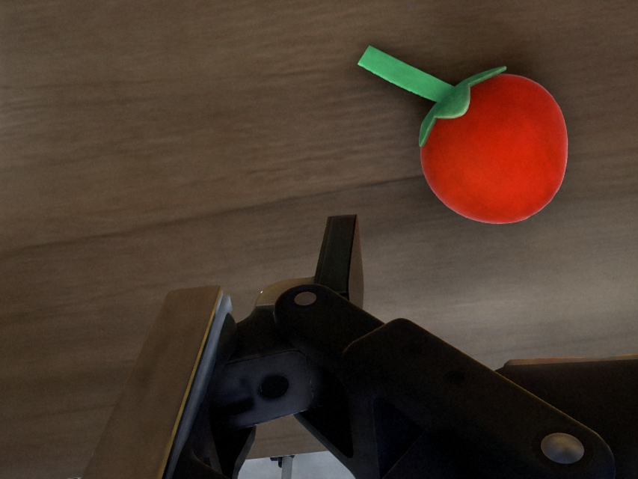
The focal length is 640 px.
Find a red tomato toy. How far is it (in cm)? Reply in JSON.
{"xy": [494, 142], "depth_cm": 20.5}
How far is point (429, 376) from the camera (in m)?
0.088
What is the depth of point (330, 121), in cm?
24.9
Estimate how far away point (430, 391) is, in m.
0.085
